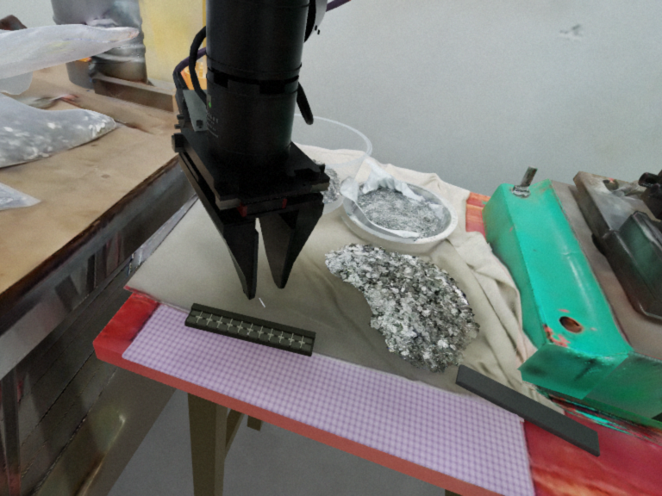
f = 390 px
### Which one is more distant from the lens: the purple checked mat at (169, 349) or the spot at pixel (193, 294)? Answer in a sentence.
Measured from the camera, the farther of the purple checked mat at (169, 349) and the spot at pixel (193, 294) is the spot at pixel (193, 294).

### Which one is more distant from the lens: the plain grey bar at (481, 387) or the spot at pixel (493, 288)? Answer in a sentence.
Measured from the camera, the farther of the plain grey bar at (481, 387) and the spot at pixel (493, 288) is the spot at pixel (493, 288).

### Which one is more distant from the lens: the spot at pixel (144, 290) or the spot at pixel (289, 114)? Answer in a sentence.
Measured from the camera, the farther of the spot at pixel (144, 290) and the spot at pixel (289, 114) is the spot at pixel (144, 290).

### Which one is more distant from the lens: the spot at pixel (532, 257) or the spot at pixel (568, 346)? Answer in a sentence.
Measured from the camera, the farther of the spot at pixel (532, 257) and the spot at pixel (568, 346) is the spot at pixel (532, 257).

